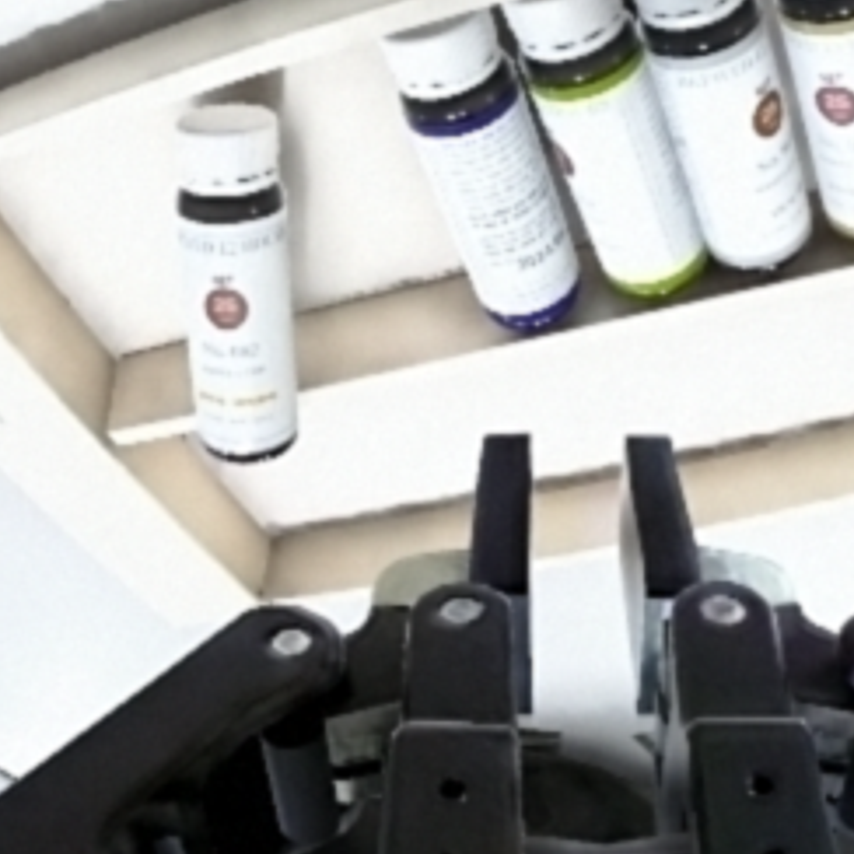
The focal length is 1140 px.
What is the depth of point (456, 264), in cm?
27.2
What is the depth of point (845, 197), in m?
0.228
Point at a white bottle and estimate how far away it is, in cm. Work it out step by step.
Position in the image: (243, 425)
Endpoints: (186, 326), (293, 320)
Size in the image = sqrt((293 - 186)^2 + (326 - 320)^2) = 107 px
Actual size ≈ 2.3 cm
Distance from the camera = focal length * actual size / size in the image = 1140 * 2.3 / 107 = 24.5 cm
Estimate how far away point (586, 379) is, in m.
0.302
